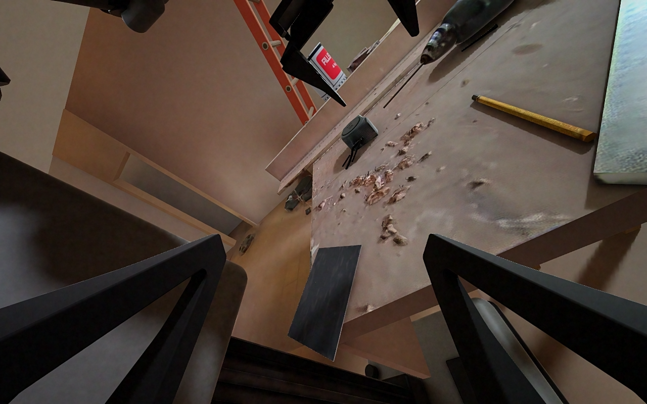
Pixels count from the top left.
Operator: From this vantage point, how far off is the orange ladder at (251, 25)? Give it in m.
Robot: Looks like 1.09 meters.
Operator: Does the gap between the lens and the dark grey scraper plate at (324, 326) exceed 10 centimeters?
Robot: yes
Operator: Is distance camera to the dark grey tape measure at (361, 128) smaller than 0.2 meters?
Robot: no
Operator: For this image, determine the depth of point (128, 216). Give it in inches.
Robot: Approximately 8 inches.
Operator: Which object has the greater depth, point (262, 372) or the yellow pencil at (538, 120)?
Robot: Point (262, 372).
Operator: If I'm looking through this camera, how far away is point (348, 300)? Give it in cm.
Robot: Roughly 23 centimeters from the viewpoint.
